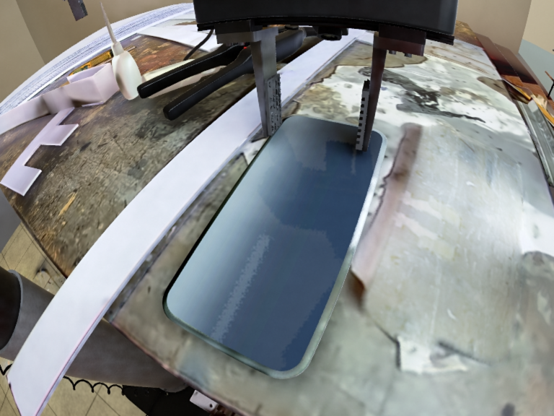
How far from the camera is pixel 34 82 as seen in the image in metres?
0.558

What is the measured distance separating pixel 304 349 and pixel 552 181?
283mm

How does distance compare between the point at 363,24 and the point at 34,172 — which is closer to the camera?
the point at 363,24

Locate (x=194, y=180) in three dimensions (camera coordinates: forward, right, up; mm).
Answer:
(178, -57, 19)

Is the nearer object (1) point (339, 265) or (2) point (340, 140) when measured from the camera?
(1) point (339, 265)

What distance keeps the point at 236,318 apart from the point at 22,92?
104.2 cm

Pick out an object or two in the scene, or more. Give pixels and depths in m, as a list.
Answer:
- phone [292,245]: 0.133 m
- long white strip [191,35]: 0.430 m
- white sheet [49,76]: 0.552 m
- long white board [74,295]: 0.133 m

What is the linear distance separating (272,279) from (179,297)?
0.048m

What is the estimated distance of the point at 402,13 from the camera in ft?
0.294

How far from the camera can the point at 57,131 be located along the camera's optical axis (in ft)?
0.954

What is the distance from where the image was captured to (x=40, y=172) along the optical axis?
0.788 feet

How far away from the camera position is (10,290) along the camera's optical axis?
0.280 meters

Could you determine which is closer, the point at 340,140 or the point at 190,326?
the point at 190,326

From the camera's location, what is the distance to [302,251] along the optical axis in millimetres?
130

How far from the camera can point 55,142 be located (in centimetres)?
26.9

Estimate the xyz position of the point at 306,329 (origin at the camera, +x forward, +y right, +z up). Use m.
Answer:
(0.107, 0.013, -0.053)

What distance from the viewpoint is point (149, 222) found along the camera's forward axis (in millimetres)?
161

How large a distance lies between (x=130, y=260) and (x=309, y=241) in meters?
0.107
